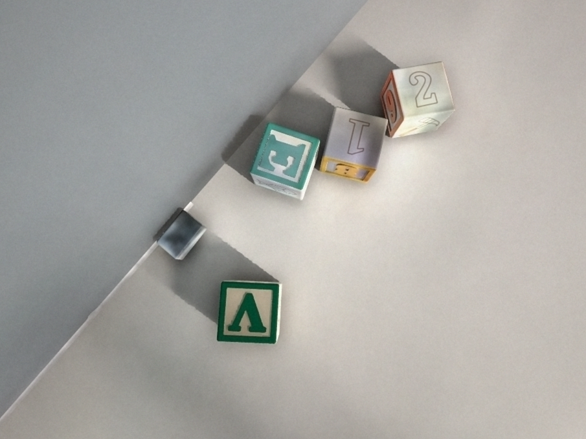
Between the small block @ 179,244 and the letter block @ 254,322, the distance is 0.06m.
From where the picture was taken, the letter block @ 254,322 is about 0.19m away.
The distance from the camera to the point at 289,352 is 0.22m.
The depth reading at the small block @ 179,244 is 0.22m.
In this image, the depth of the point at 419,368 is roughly 0.22m.
